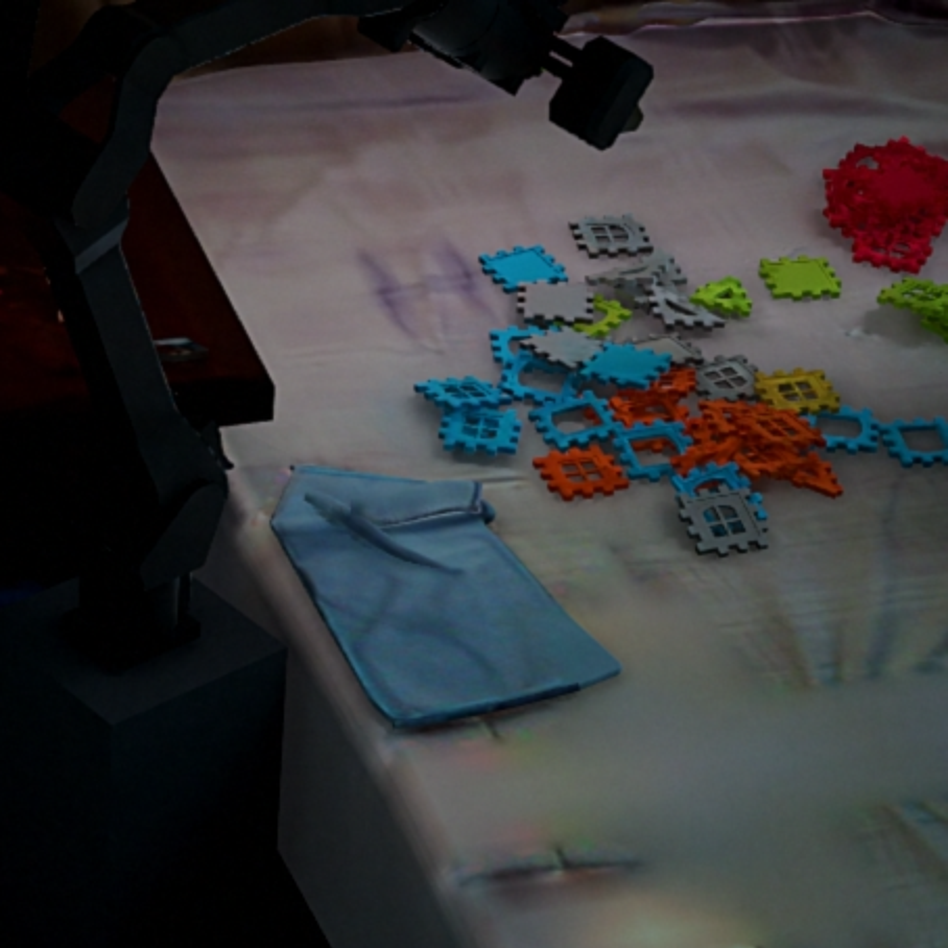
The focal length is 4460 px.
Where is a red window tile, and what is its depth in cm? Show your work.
Location: (913, 266)
Endpoints: (852, 248), (931, 255)
Span in pixels = √((931 − 852)² + (255 − 248)²) = 79 px
Real span ≈ 5.8 cm
Depth = focal length × real span / span in pixels = 4460 × 5.8 / 79 = 327.4 cm
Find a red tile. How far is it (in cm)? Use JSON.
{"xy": [834, 211], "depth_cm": 326.9}
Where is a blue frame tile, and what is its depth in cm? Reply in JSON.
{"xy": [625, 456], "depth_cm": 299.3}
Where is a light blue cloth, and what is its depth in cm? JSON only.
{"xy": [343, 533], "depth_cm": 290.2}
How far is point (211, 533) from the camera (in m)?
2.759
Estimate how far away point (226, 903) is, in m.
2.895
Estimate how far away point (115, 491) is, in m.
2.760
